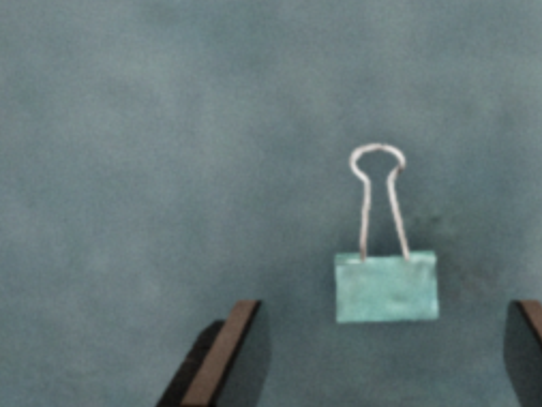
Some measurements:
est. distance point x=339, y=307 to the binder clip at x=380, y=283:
0.015 m
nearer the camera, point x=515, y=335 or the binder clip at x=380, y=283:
point x=515, y=335
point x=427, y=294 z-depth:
0.126 m
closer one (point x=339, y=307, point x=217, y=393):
point x=217, y=393
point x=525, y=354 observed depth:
0.092 m
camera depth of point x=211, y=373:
0.093 m
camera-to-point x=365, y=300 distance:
0.131 m
